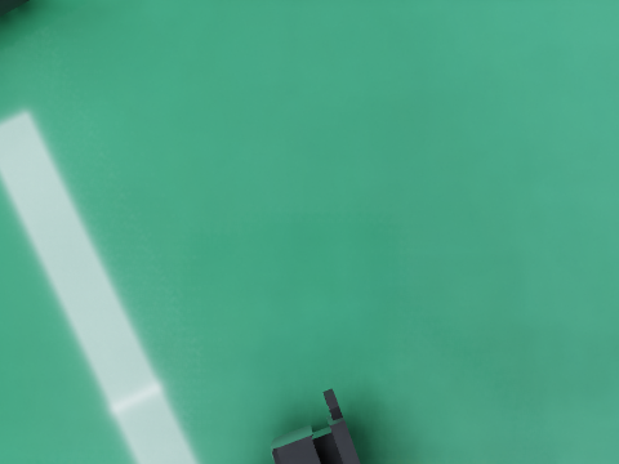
Judging by eye, the spot at (128, 370) is 114 millimetres from the camera.
The camera's distance to the spot at (543, 161) comes out to 118 millimetres.
distance from the spot at (75, 10) to the spot at (583, 304) is roughly 74 millimetres
The camera sees the spot at (436, 12) at a depth of 119 millimetres.
Judging by eye, the spot at (583, 304) is 116 millimetres from the camera.
distance from the spot at (150, 76) to the spot at (543, 161) is roughly 51 millimetres
From where the picture was taken, the spot at (150, 76) is about 117 millimetres away.
The estimated depth of the spot at (75, 10) from the camera is 118 millimetres.
